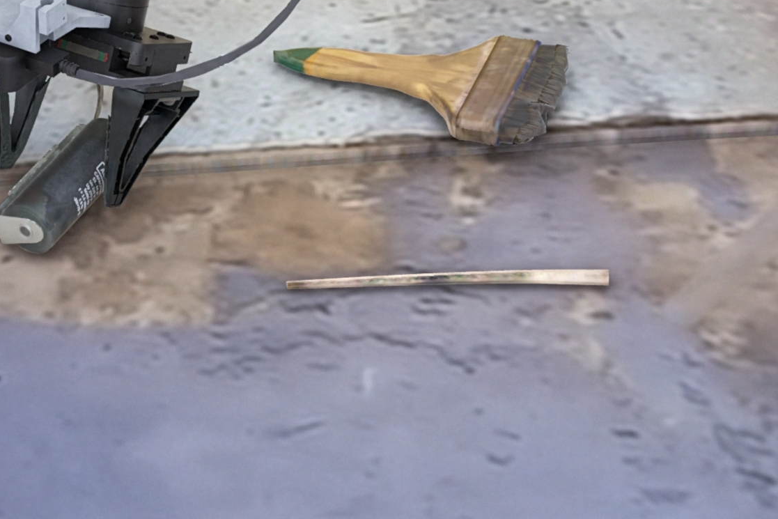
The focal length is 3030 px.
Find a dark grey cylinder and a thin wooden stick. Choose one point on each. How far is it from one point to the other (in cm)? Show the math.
Dark grey cylinder: pixel (80, 168), depth ≈ 176.2 cm
Thin wooden stick: pixel (512, 278), depth ≈ 172.3 cm
Offset in the image plane ≈ 25.7 cm
Depth offset = 176.2 − 172.3 = 3.9 cm
Total distance = √(offset in the image plane² + depth offset²) = √(25.7² + 3.9²) = 26.0 cm
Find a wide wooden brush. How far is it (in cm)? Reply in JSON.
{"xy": [508, 70], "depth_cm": 186.3}
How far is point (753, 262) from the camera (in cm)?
174.4
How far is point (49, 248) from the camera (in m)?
1.744
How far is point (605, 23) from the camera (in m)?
1.946
